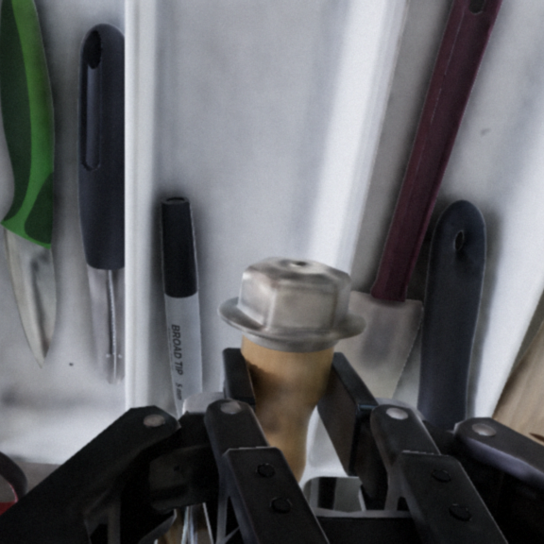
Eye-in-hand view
Relative to where the gripper currently aims, the maroon handled spatula at (457, 59) lies 89 mm right and 113 mm up.
Relative to where the gripper currently aims, the green paring knife at (30, 227) lies 113 mm left and 35 mm up.
The arm's lateral step to align the jaws with the black handled utensil at (453, 331) is 107 mm right.
The gripper's remaining advance to be level with the maroon handled spatula at (457, 59) is 84 mm.
The gripper's remaining advance to be level with the green paring knife at (30, 227) is 101 mm.
Seen from the camera, the black handled utensil at (453, 331) lies at a depth of 259 mm.
The gripper's remaining advance to be level with the marker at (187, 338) is 103 mm.
